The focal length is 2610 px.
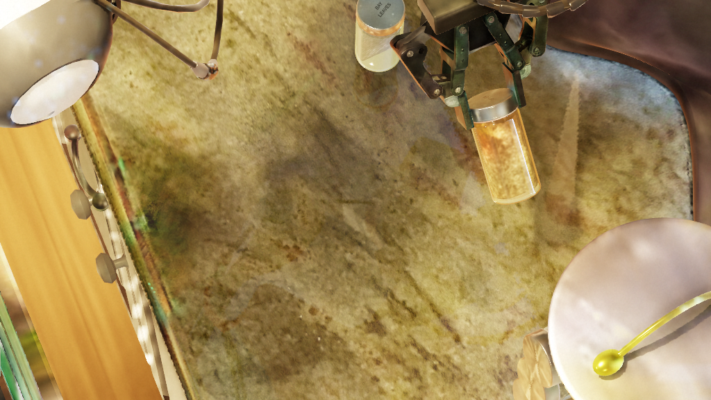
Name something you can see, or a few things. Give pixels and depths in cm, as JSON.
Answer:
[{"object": "spice jar", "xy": [519, 179], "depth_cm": 223.1}]

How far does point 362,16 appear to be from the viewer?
235.7cm

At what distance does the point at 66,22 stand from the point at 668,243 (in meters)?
0.558

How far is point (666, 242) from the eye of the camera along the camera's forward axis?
201.5 centimetres

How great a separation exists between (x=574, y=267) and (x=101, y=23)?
0.478 metres

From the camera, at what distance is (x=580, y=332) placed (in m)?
1.985

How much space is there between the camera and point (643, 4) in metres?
2.348

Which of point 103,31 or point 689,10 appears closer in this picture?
point 103,31

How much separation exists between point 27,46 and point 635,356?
0.561m

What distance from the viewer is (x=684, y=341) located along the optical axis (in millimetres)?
1981

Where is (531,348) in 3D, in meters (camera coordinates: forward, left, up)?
(2.019, -0.136, -0.115)

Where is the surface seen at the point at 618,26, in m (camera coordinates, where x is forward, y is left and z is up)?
(2.384, -0.240, 0.159)

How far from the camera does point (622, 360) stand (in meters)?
1.966

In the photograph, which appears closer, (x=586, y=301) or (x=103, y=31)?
(x=103, y=31)

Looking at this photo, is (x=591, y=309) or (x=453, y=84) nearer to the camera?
(x=591, y=309)

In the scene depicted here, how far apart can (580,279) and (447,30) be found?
8.96 inches

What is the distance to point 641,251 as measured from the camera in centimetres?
201.1

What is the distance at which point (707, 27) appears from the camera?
2.346 m
